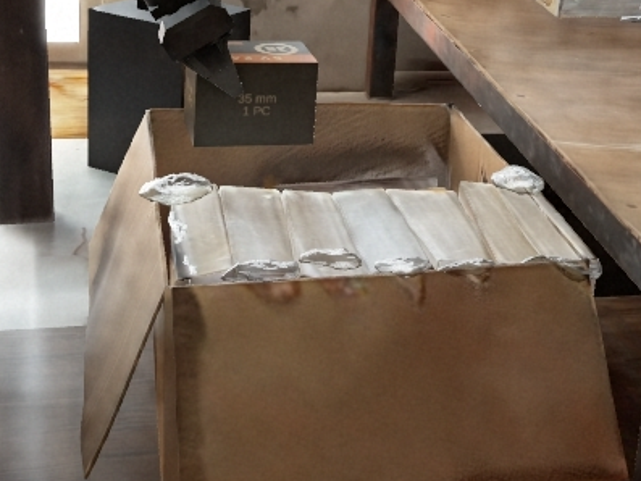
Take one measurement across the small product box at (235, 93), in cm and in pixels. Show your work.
True size ~ 12.7 cm
Opposite edges: (184, 93), (316, 93)
Size in pixels = 316 - 184 = 132 px
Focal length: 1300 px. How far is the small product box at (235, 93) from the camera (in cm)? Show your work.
Depth = focal length * true size / size in pixels = 1300 * 12.7 / 132 = 125.1 cm
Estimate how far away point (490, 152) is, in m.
1.258
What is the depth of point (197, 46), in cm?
111.4
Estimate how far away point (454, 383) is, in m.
0.936
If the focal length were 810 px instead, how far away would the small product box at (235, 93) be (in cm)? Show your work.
Depth = focal length * true size / size in pixels = 810 * 12.7 / 132 = 77.9 cm
